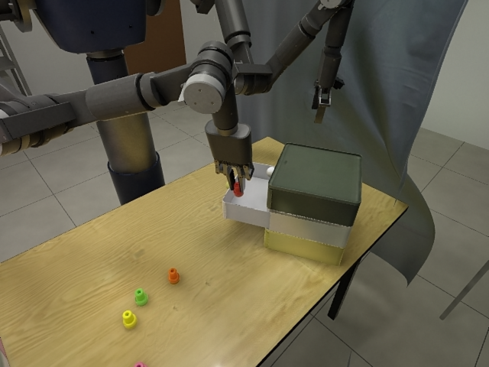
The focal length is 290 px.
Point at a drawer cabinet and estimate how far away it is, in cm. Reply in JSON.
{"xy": [304, 199], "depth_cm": 63.9}
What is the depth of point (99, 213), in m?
1.918
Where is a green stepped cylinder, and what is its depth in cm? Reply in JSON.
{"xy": [143, 297], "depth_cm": 64.1}
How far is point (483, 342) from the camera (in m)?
1.307
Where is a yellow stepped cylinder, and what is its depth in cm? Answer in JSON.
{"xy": [128, 318], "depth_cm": 59.2}
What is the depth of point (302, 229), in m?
0.695
